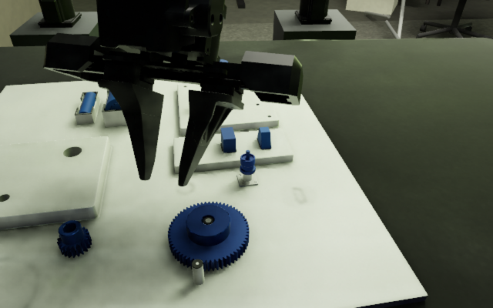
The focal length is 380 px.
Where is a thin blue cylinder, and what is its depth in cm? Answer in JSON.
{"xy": [91, 99], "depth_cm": 45.0}
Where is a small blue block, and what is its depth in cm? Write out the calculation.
Position in the image: (263, 143)
Edges: (263, 127), (264, 149)
Span in pixels = sqrt((264 - 263)**2 + (149 - 127)**2) = 22 px
True span ~ 2.2 cm
Distance from the camera = focal length * true span / span in pixels = 380 * 2.2 / 22 = 38.0 cm
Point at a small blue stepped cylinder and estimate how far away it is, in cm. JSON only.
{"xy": [244, 169], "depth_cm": 34.2}
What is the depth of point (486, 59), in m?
0.614
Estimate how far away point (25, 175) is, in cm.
33.7
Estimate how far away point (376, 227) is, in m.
0.310
